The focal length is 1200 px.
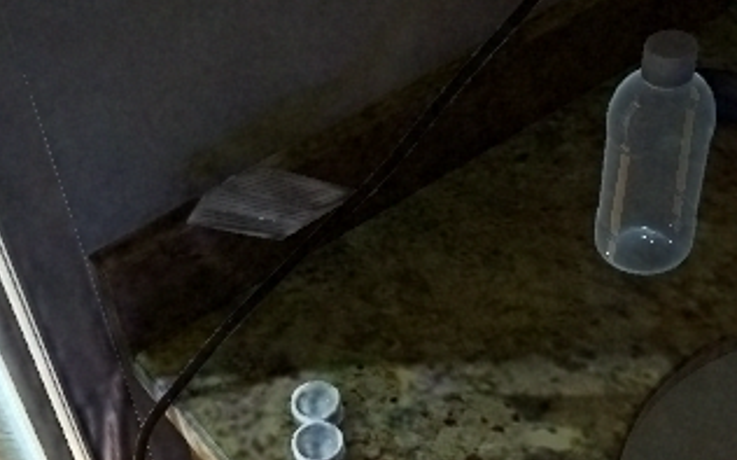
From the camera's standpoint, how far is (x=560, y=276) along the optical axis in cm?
80.9

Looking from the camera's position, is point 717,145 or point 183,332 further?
point 717,145

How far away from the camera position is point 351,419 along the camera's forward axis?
28.92 inches

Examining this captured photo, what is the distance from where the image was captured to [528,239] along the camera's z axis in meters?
0.84

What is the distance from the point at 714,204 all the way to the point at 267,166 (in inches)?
11.91

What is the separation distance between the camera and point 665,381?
2.445ft

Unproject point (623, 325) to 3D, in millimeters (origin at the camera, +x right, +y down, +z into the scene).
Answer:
(157, 61, 776)

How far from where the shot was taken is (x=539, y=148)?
901 mm

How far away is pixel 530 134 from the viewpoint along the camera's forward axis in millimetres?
913

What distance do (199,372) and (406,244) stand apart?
0.568 feet

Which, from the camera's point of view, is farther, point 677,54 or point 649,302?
point 649,302

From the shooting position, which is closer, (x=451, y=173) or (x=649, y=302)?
(x=649, y=302)

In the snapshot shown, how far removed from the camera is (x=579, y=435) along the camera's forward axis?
2.354 ft

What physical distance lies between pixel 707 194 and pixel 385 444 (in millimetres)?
295

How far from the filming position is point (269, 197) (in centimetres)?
73.7

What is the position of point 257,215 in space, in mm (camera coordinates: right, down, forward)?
(-66, -8, 718)

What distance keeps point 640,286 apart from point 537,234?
0.256 feet

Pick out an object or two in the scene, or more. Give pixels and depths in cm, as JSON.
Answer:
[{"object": "clear plastic water bottle", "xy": [640, 206], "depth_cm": 76.0}, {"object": "translucent ridged packaging", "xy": [213, 211], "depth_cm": 73.8}]
